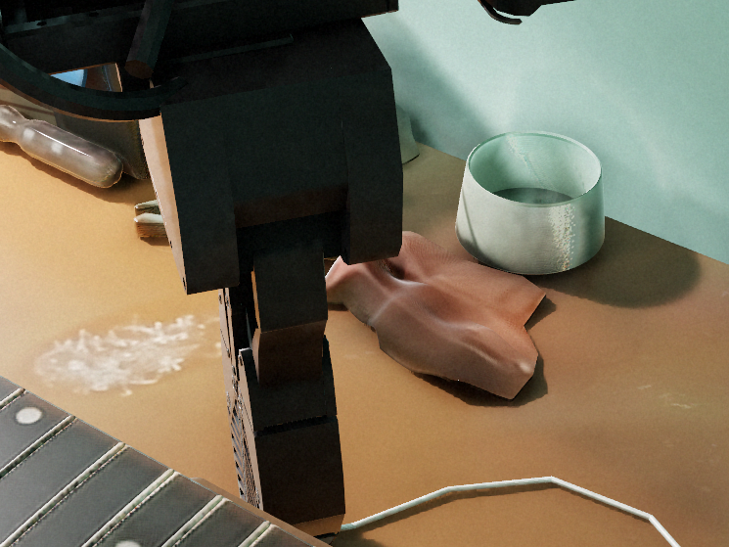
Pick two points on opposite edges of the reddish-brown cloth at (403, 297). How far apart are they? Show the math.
Actual size ≈ 8.9 cm
Edge pixels: (330, 268), (537, 351)
Size in pixels = √((537 - 330)² + (351 - 268)²) = 223 px
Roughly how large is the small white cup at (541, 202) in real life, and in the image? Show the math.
Actual size ≈ 5.8 cm
Edge pixels: (459, 202), (603, 202)
Size in pixels = 603 - 459 = 144 px
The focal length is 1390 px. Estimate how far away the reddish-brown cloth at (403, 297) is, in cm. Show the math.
Depth = focal length · actual size / size in pixels = 1390 · 8.9 / 223 = 55.5 cm
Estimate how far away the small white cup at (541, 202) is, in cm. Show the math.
Depth = focal length · actual size / size in pixels = 1390 · 5.8 / 144 = 56.0 cm
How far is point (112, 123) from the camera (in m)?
0.61
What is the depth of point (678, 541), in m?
0.45
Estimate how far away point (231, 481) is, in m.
0.48
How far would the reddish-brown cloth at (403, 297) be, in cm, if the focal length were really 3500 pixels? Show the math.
Depth = focal length · actual size / size in pixels = 3500 · 8.9 / 223 = 139.7 cm
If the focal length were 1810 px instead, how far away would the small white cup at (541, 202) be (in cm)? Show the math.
Depth = focal length · actual size / size in pixels = 1810 · 5.8 / 144 = 72.9 cm
